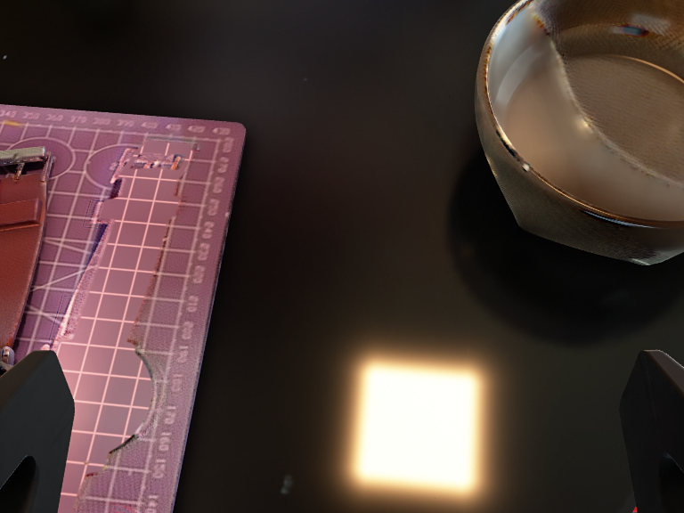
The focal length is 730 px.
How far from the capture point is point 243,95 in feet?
1.006

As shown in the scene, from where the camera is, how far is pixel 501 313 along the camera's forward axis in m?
0.261

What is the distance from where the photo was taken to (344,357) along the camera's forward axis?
0.835 feet

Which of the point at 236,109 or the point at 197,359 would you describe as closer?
the point at 197,359

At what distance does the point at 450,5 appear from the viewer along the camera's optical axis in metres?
0.327

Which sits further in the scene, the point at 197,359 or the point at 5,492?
the point at 197,359

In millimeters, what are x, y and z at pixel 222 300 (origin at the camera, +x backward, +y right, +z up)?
(-265, -44, -16)

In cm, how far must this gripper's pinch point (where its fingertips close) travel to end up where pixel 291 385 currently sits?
14.3

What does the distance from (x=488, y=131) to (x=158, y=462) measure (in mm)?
152

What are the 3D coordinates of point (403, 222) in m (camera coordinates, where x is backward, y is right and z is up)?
(-0.278, 0.024, 0.013)

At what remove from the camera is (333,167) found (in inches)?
11.40

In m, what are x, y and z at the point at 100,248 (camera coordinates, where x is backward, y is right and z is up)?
(-0.272, -0.090, 0.003)

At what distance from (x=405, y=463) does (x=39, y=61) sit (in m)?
0.229

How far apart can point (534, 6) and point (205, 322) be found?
164 mm

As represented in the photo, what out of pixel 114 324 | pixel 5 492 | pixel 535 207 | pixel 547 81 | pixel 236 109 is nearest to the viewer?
pixel 5 492

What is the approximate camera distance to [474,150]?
11.49 inches

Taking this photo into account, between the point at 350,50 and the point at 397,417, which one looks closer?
the point at 397,417

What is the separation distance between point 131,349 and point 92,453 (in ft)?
0.120

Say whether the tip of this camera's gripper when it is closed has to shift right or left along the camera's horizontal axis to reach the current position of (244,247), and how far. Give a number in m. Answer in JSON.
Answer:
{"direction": "left", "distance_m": 0.038}

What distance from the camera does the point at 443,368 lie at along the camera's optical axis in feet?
0.827

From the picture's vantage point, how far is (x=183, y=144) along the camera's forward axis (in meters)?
0.292

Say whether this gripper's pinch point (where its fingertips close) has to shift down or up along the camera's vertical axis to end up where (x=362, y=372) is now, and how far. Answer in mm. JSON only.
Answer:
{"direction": "down", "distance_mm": 22}

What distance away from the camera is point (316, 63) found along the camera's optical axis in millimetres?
314

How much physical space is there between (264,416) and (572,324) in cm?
11.2

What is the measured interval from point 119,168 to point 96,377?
0.085m

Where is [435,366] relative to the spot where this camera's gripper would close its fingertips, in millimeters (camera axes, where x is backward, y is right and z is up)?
(-141, 31, -20)

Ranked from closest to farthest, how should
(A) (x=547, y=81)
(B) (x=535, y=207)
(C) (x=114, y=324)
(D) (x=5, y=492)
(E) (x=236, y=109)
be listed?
(D) (x=5, y=492) → (B) (x=535, y=207) → (C) (x=114, y=324) → (A) (x=547, y=81) → (E) (x=236, y=109)
